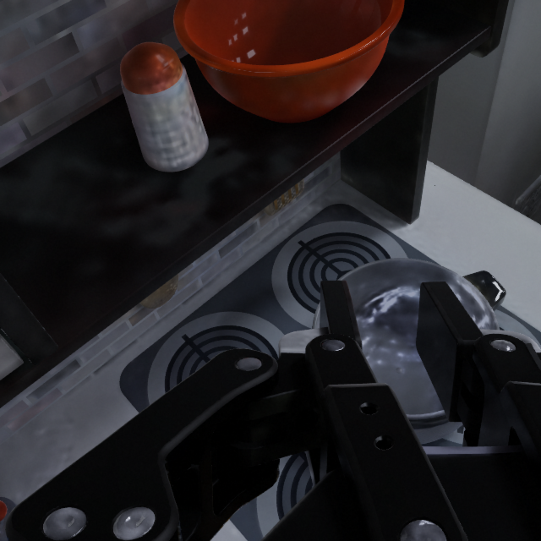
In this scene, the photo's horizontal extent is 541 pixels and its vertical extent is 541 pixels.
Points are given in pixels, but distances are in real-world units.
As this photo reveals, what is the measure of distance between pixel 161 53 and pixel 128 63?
15 mm

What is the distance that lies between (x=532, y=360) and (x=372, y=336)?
0.351 meters

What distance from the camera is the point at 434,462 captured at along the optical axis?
0.095 meters

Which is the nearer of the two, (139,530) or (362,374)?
(139,530)

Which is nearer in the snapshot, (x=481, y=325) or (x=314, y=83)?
(x=314, y=83)

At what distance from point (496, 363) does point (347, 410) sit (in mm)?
39

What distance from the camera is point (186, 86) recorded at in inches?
10.97

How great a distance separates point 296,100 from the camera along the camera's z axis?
0.276m

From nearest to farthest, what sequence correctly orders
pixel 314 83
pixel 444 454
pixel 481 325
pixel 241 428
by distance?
1. pixel 444 454
2. pixel 241 428
3. pixel 314 83
4. pixel 481 325

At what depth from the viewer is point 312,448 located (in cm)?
12.6

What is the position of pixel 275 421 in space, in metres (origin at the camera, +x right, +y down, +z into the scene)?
(0.001, 0.031, 0.123)

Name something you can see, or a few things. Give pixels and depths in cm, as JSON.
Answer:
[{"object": "white shaker", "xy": [166, 90], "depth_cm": 27.0}]

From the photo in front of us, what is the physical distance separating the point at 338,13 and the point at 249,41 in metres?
0.051

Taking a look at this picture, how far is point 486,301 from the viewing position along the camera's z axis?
0.411 m

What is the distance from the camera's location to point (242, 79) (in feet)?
0.889

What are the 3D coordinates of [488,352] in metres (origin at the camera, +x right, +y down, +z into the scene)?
(0.044, 0.016, 0.122)

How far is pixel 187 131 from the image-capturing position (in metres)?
0.290

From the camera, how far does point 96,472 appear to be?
0.294 ft
